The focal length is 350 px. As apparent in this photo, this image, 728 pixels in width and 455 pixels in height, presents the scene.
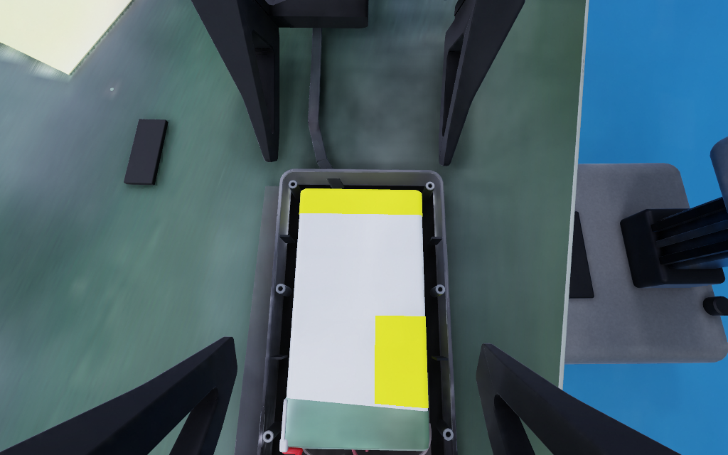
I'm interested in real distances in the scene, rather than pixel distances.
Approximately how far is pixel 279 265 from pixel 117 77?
165 mm

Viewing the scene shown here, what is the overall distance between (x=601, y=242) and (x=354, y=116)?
0.817 m

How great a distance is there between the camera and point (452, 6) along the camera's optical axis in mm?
229

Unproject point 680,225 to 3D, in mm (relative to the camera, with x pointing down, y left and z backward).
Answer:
(-5, -606, -675)

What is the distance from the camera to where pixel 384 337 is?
0.144 m

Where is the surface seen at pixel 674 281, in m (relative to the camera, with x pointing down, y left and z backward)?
(0.108, -0.615, -0.698)

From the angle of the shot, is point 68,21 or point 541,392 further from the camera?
point 68,21

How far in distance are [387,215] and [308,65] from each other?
4.69 inches

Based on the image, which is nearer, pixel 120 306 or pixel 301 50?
pixel 120 306

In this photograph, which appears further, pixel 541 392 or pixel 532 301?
pixel 532 301

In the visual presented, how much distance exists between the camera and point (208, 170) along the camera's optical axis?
0.650ft

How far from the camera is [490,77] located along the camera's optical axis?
0.214 metres

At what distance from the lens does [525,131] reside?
8.01 inches

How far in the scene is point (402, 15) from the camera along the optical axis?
22.8 centimetres

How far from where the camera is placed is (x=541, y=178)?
0.195 metres

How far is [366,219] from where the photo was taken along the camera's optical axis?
0.159m

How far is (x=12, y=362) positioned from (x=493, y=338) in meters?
0.234
